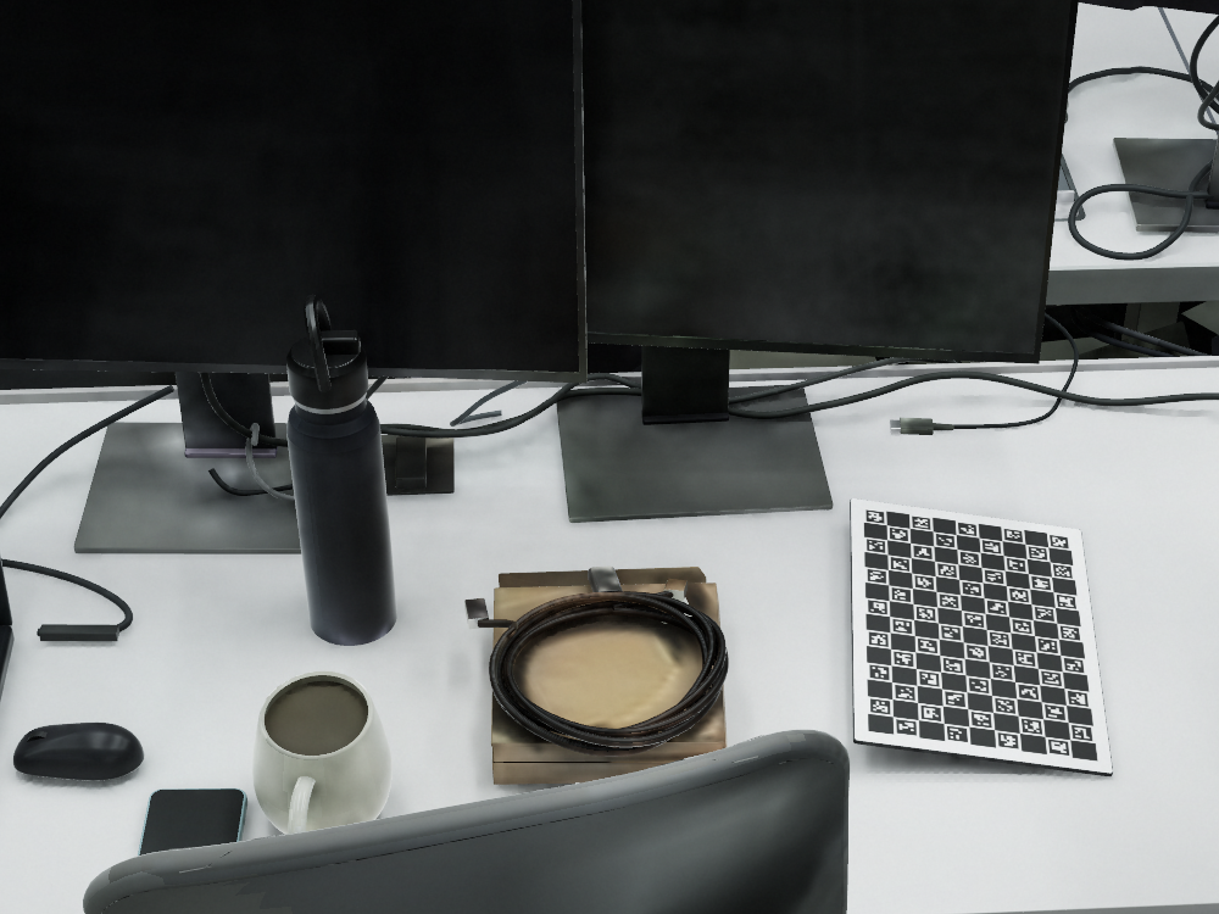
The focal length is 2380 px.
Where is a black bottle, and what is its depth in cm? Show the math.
Position in the image: (356, 596)
Opposite edges: (291, 474), (383, 465)
Size in pixels = sqrt((383 - 291)^2 + (474 - 465)^2) = 92 px
Real size: about 7.1 cm
Depth = focal length * real size / size in pixels = 2380 * 7.1 / 92 = 183.7 cm
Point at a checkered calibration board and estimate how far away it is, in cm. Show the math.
Position in the image: (925, 662)
Opposite edges: (850, 620), (1096, 652)
Size in pixels = sqrt((1096 - 850)^2 + (652 - 620)^2) = 248 px
Real size: about 20.2 cm
Depth = focal length * real size / size in pixels = 2380 * 20.2 / 248 = 193.9 cm
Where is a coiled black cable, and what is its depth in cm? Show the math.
Position in the image: (624, 601)
Opposite edges: (492, 692), (722, 633)
Size in pixels = sqrt((722 - 492)^2 + (692 - 633)^2) = 237 px
Real size: about 18.7 cm
Depth = focal length * real size / size in pixels = 2380 * 18.7 / 237 = 187.8 cm
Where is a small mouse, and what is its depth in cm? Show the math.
Position in the image: (54, 757)
Opposite edges: (14, 751), (143, 751)
Size in pixels = 143 - 14 = 129 px
Real size: about 9.6 cm
Depth = focal length * real size / size in pixels = 2380 * 9.6 / 129 = 177.1 cm
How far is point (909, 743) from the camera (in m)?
1.809
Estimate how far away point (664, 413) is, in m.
2.140
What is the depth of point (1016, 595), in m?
1.961
